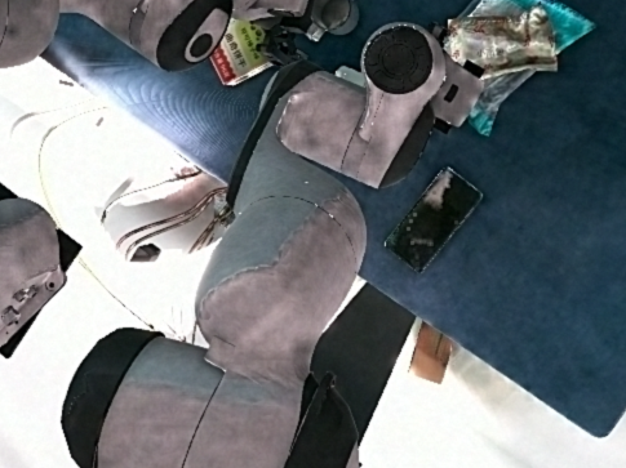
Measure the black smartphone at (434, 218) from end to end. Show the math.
Physical span ~ 16.1 cm
Opposite edges: (401, 260), (465, 180)
Span in pixels = sqrt((465 - 401)**2 + (260 - 180)**2) = 102 px
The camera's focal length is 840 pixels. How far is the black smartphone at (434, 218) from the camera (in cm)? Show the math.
Depth = focal length * physical span / span in pixels = 840 * 16.1 / 102 = 132.6 cm
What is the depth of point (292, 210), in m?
0.652
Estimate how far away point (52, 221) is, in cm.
122.6
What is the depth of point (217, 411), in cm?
57.1
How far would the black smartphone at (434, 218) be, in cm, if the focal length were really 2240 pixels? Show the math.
Depth = focal length * physical span / span in pixels = 2240 * 16.1 / 102 = 353.6 cm
